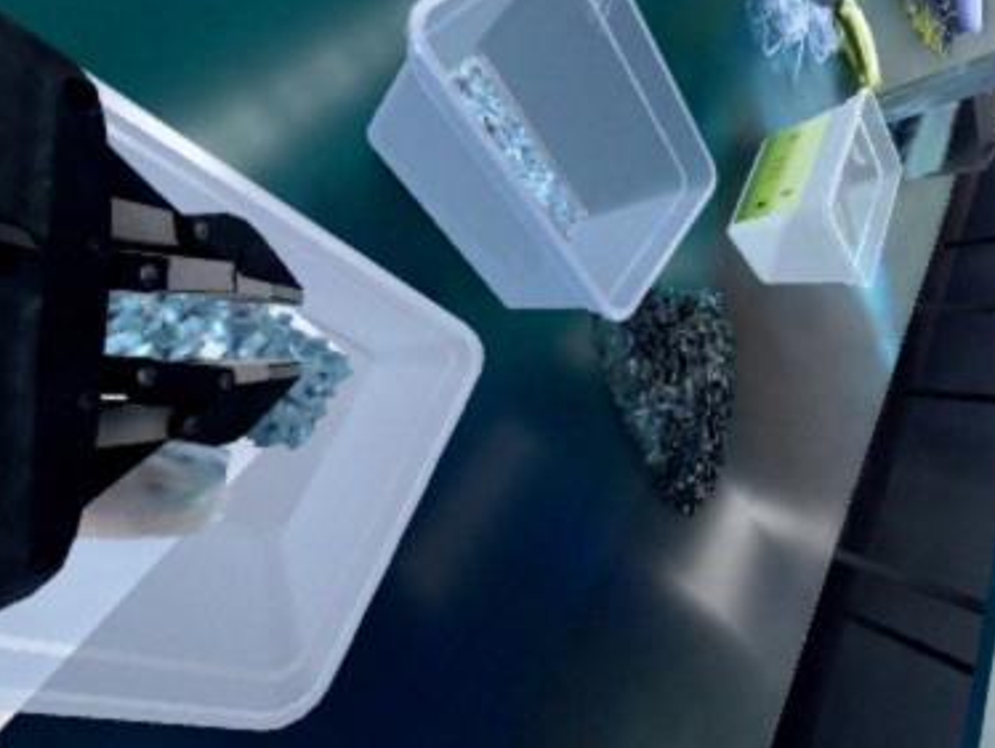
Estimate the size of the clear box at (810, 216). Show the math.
Actual span ≈ 21.2 cm
Edge pixels: (794, 281), (839, 107)
Apparent span = sqrt((839 - 794)^2 + (281 - 107)^2) = 180 px
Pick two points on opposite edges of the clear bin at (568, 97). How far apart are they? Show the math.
Actual span ≈ 18.7 cm
Edge pixels: (434, 217), (664, 64)
Apparent span = sqrt((664 - 434)^2 + (217 - 64)^2) = 276 px
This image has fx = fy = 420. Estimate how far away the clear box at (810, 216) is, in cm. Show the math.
Depth = focal length * actual span / apparent span = 420 * 21.2 / 180 = 49.5 cm
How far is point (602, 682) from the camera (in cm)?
42.3
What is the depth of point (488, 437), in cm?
35.4
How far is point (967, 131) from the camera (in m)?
0.782
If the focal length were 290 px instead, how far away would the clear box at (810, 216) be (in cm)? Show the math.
Depth = focal length * actual span / apparent span = 290 * 21.2 / 180 = 34.2 cm
